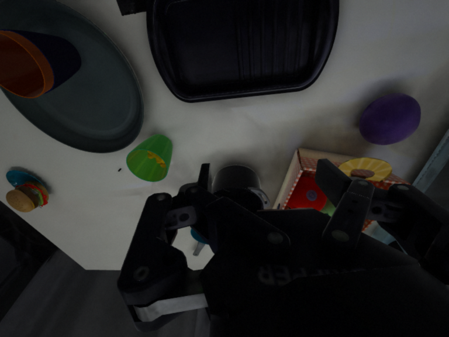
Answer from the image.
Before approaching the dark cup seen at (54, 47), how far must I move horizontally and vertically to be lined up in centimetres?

Left by 26.5 cm / up by 10.0 cm.

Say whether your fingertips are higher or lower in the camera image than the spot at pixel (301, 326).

Higher.

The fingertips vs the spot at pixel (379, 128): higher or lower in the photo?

Lower.

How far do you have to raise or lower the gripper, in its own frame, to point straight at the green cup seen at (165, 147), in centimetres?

Down by 6.2 cm.

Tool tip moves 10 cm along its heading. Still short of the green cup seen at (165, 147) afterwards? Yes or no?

Yes.

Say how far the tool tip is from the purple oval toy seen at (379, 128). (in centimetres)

~25.6 cm.

